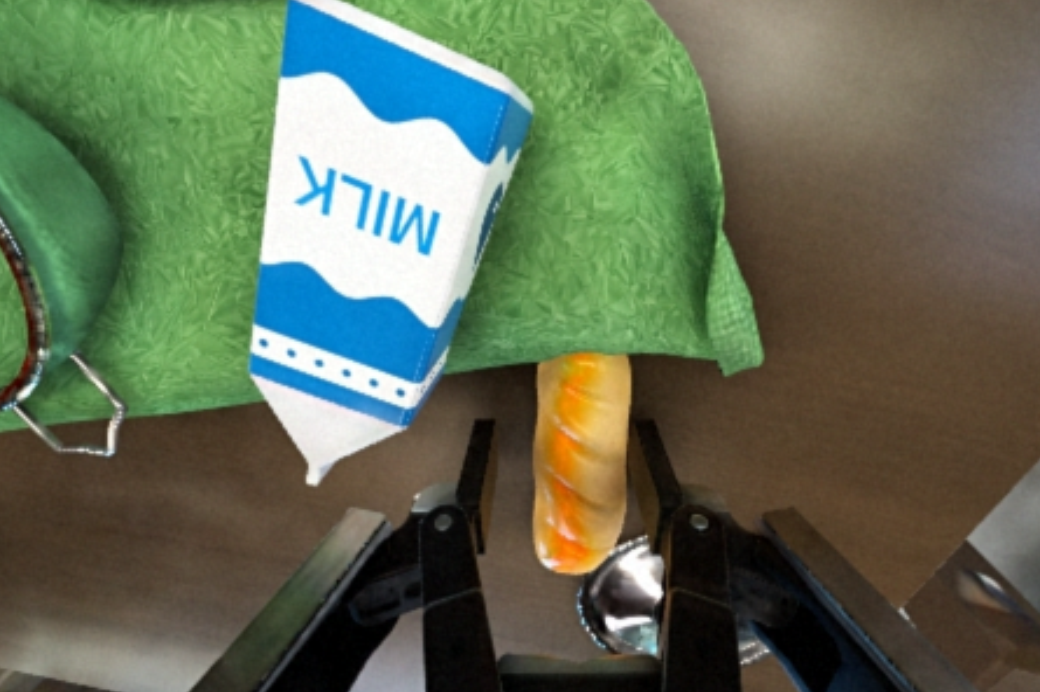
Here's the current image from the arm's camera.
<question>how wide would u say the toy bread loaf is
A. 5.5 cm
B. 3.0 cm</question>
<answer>B. 3.0 cm</answer>
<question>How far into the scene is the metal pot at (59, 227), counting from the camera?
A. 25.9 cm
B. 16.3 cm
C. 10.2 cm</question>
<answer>C. 10.2 cm</answer>
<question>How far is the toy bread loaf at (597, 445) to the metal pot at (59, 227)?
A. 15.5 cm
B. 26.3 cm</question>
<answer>A. 15.5 cm</answer>
